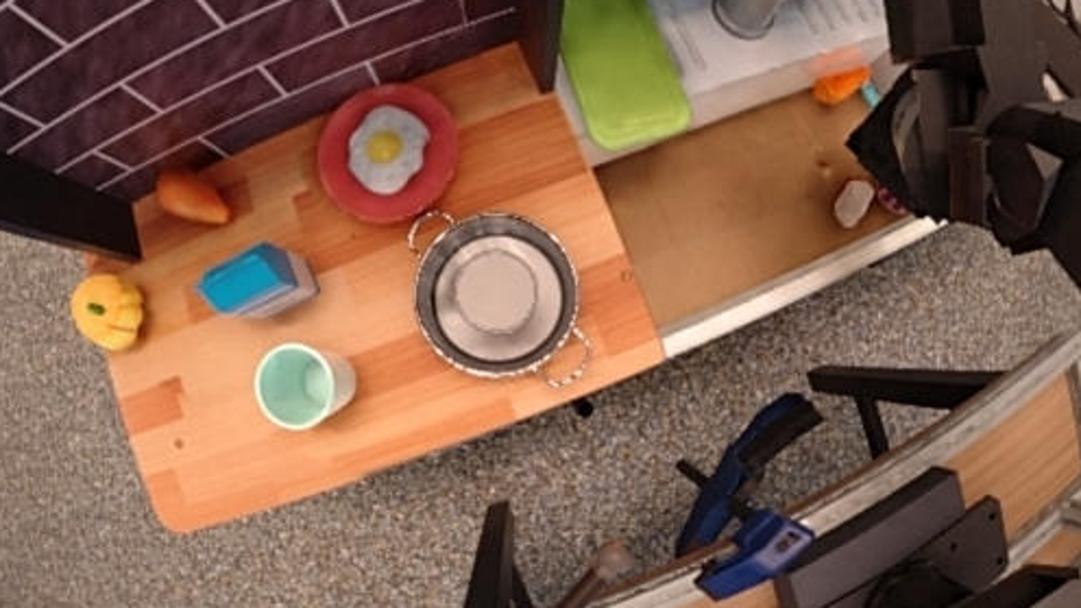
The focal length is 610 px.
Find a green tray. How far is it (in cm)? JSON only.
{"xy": [620, 88], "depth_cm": 40.0}
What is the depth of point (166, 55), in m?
0.270
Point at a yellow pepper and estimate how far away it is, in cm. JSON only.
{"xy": [107, 317], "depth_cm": 35.1}
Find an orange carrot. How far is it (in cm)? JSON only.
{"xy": [177, 199], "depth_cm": 37.7}
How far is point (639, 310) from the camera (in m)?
0.387
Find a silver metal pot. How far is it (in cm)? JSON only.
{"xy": [508, 232], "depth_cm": 39.0}
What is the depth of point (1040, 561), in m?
0.343
